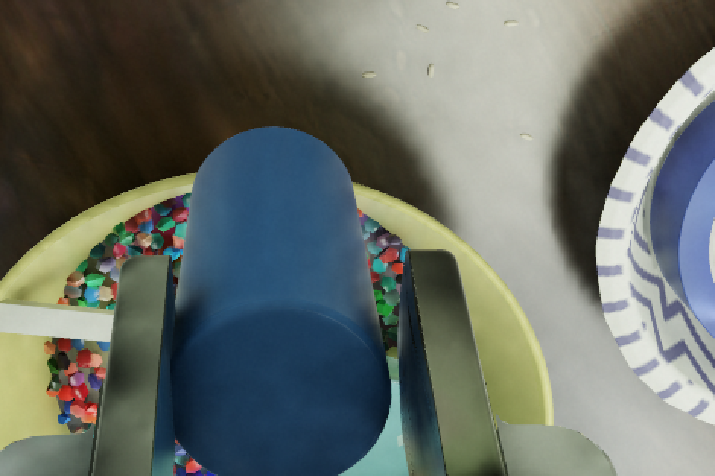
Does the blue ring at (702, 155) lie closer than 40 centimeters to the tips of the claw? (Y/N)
Y
